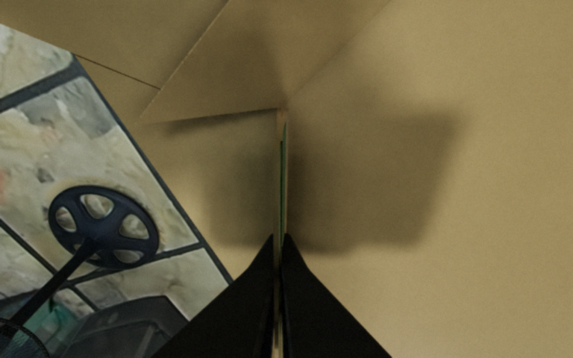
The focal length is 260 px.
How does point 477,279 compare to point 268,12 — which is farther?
point 477,279

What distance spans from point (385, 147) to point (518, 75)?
0.167 ft

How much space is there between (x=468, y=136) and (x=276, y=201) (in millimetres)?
86

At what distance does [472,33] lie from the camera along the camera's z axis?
88 mm

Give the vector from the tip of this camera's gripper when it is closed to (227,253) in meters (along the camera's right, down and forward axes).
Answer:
(-0.029, 0.011, 0.023)

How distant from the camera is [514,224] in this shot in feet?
0.408

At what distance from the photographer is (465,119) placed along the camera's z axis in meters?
0.101

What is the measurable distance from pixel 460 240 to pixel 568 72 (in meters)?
0.079

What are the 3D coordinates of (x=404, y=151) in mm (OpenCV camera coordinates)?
(49, -12, 108)

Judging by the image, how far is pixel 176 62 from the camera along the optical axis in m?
0.095

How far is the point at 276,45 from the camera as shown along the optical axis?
3.24 inches

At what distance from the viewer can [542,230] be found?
12.6cm

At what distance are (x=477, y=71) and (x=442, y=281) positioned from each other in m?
0.109

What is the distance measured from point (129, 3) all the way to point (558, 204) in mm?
192

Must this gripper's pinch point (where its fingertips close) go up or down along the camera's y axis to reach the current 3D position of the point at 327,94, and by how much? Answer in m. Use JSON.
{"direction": "up", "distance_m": 0.061}

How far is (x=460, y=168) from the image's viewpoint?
0.111 m

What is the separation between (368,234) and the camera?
0.129 meters

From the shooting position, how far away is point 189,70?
0.261 feet

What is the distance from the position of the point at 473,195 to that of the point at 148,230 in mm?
1145

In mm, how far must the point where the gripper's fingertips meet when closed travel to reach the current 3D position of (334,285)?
52

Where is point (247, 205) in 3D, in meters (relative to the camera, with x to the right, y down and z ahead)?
(-0.019, 0.013, 0.125)

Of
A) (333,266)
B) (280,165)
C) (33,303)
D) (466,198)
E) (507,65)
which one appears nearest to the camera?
(280,165)

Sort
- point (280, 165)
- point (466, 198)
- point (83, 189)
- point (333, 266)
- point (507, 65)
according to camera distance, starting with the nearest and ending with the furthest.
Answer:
point (280, 165)
point (507, 65)
point (466, 198)
point (333, 266)
point (83, 189)

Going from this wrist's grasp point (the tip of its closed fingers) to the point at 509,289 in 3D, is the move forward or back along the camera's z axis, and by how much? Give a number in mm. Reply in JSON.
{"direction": "forward", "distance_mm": 29}

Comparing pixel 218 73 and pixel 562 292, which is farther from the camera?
pixel 562 292

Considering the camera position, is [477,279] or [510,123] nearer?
[510,123]

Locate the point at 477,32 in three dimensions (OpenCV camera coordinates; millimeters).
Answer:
(64, -49, 87)
